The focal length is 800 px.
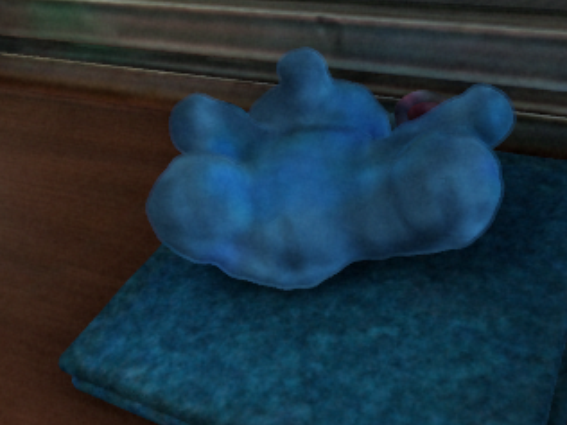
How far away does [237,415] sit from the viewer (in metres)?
0.153

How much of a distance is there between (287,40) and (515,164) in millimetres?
72

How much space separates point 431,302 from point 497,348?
0.061ft

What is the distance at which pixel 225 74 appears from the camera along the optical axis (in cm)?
25.6

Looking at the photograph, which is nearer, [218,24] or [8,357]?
[8,357]

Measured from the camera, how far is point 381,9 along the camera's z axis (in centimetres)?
21.4

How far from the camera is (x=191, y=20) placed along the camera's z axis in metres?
0.237

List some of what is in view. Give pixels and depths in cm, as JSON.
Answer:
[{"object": "blue plush toy", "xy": [365, 183], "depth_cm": 16.7}]

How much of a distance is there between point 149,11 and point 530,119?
0.116 metres

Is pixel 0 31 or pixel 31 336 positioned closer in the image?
pixel 31 336

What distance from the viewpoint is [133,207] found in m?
0.228

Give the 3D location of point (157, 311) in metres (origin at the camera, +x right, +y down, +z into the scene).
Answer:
(-0.028, 0.022, 0.181)

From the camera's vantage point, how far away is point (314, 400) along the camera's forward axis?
6.01 inches

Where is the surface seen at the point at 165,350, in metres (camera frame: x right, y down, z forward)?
(-0.025, 0.029, 0.170)

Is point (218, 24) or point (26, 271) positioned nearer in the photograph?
point (26, 271)

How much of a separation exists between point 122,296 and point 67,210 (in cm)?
5.6

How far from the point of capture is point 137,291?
0.187m

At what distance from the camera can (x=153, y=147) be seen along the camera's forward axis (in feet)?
0.826
